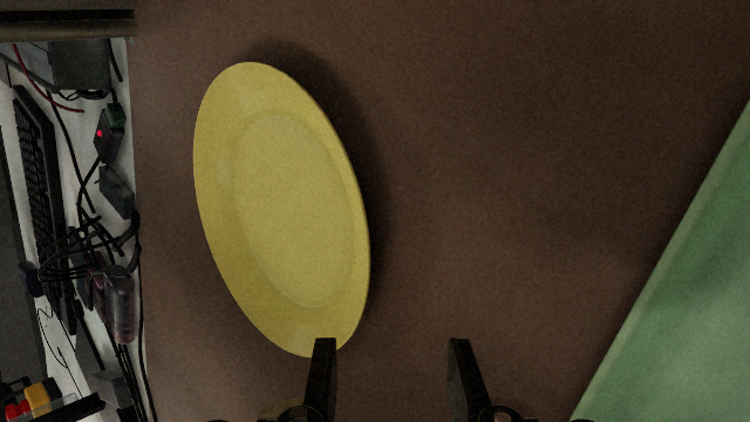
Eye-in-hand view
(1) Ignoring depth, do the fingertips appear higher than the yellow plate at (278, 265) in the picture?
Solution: no
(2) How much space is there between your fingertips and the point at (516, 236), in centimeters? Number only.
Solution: 7.7
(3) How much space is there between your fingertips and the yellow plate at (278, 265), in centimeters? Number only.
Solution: 18.9
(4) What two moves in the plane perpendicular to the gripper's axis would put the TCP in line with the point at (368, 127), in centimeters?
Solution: left: 0.9 / up: 6.6
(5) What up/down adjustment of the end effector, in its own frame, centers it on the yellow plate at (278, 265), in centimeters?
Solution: down: 3.7
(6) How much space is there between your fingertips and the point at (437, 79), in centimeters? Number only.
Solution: 12.2
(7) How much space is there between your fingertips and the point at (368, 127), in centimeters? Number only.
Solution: 12.8
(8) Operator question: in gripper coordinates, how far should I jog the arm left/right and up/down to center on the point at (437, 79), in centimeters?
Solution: right: 2.1 / up: 9.2
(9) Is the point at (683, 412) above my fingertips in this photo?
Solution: no
